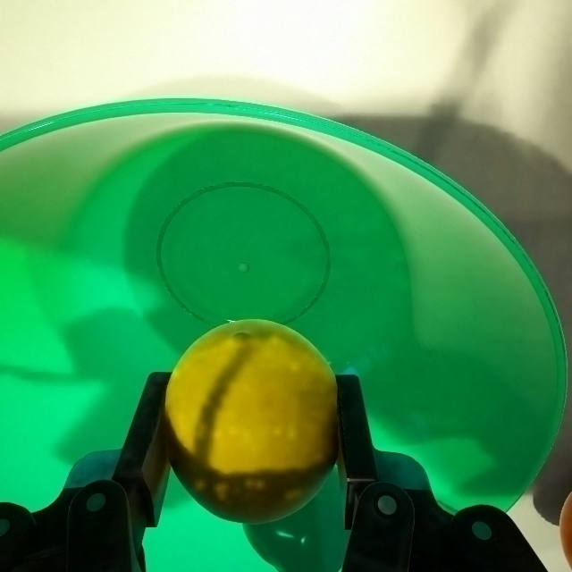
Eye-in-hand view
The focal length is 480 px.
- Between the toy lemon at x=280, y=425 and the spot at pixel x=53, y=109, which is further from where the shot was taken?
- the spot at pixel x=53, y=109
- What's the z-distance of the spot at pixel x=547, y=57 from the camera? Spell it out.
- one hundred forty-two millimetres
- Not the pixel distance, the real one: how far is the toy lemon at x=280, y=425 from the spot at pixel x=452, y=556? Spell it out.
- forty-six millimetres
